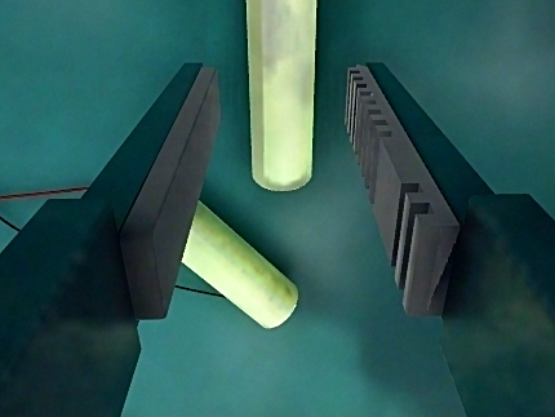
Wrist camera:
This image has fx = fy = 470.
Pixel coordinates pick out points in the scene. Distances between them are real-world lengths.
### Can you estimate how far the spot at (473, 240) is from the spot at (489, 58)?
8.1 cm

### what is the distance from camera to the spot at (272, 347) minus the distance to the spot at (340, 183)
3.5 cm

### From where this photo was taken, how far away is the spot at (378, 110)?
7.0 cm

